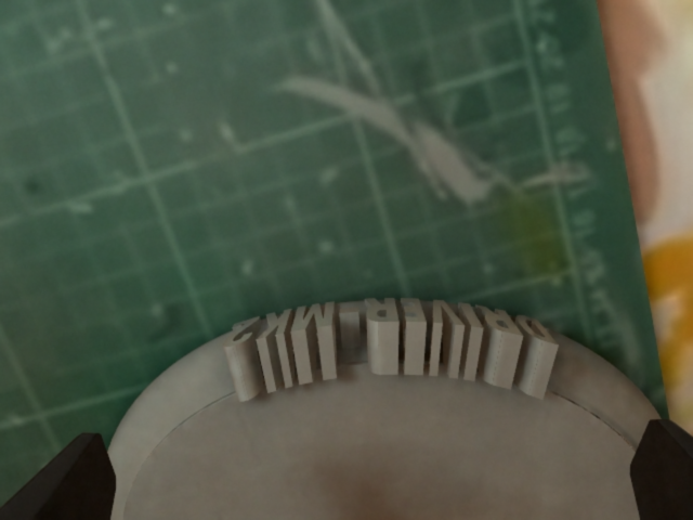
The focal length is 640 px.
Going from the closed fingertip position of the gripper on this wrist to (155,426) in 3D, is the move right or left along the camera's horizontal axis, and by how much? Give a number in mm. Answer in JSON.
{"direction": "left", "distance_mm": 50}

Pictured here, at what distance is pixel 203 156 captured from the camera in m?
0.15

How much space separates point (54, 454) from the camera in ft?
0.56

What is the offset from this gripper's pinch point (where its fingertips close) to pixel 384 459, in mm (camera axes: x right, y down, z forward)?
(5, 16, 45)

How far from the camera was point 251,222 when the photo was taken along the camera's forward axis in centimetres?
15.1

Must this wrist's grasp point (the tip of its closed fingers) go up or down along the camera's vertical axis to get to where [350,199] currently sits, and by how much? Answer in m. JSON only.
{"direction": "up", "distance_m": 0.046}

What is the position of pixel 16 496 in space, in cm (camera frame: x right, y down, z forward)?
(-4.5, 3.2, 8.7)

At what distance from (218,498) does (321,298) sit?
55 mm

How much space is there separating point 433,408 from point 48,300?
97 mm

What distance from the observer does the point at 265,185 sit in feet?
0.49

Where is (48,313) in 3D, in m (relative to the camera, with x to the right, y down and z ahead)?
(-0.074, 0.013, 0.158)

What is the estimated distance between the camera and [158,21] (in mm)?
138

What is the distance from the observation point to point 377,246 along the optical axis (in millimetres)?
152

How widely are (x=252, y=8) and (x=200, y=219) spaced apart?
0.159 feet

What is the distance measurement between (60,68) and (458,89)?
88 millimetres

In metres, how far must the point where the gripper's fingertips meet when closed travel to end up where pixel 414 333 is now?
0.04

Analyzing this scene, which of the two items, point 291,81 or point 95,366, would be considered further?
point 95,366

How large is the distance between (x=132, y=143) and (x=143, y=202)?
0.53 inches

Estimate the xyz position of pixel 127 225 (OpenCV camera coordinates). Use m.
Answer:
(-0.052, -0.008, 0.151)

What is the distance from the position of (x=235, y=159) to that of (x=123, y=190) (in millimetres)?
27

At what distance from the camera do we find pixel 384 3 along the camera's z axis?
0.14 m

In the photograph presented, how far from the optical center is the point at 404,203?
0.488 feet

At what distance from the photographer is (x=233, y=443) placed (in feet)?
0.50
